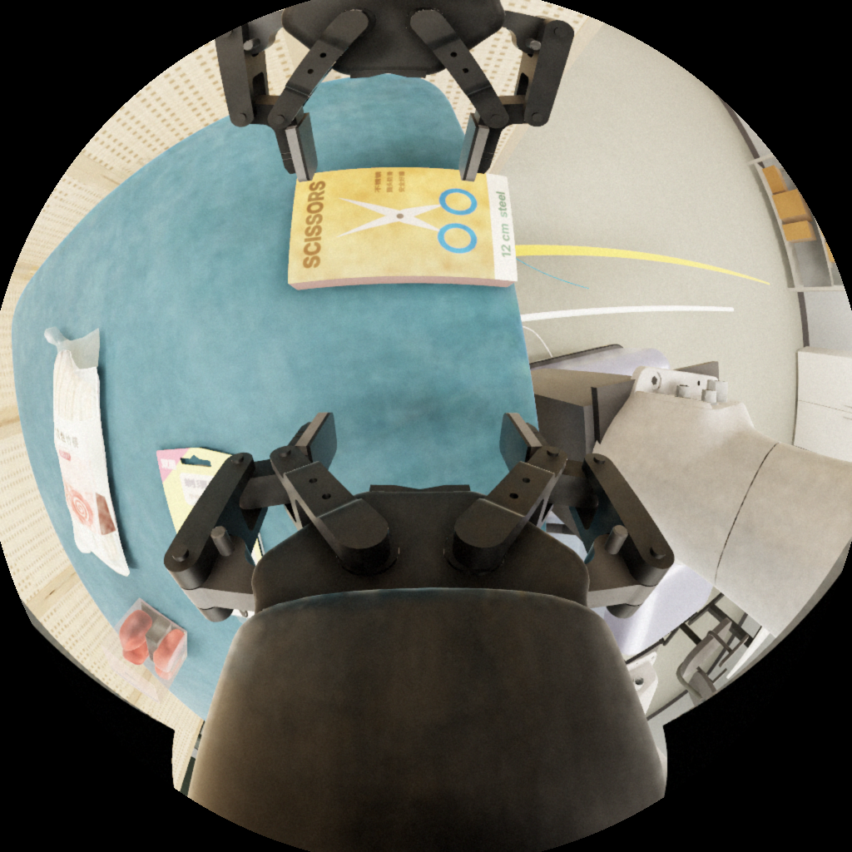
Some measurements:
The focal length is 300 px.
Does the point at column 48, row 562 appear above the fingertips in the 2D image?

No

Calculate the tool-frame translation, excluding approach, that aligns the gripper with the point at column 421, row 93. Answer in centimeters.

Right: 0.3 cm / up: 26.9 cm

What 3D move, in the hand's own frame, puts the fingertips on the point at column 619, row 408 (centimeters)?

Right: 17.1 cm / down: 1.6 cm / forward: 6.2 cm

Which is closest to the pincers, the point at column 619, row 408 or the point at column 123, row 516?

The point at column 619, row 408

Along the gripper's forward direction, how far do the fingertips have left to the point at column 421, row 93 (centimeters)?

Approx. 12.6 cm

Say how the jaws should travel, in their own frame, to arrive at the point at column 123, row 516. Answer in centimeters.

Left: 32.9 cm / down: 11.1 cm / forward: 1.0 cm

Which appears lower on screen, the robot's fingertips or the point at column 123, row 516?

The point at column 123, row 516

